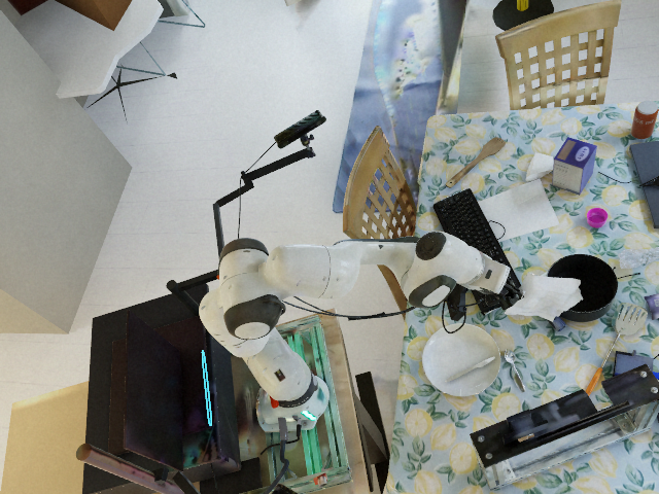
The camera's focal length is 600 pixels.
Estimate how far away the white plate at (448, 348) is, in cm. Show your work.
Real span ≈ 21.7 cm
Edge pixels: (422, 359), (500, 359)
Apparent span = 500 - 422 = 78 px
Depth = focal length * real span / apparent span = 600 * 21.7 / 78 = 166.9 cm
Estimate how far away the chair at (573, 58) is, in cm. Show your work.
Real span ≈ 37.8 cm
Edge pixels: (505, 72), (611, 51)
Apparent span = sqrt((611 - 505)^2 + (72 - 51)^2) = 108 px
Depth = focal length * real span / apparent span = 600 * 37.8 / 108 = 210.0 cm
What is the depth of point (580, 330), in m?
1.685
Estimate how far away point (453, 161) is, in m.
2.123
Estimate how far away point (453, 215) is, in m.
1.973
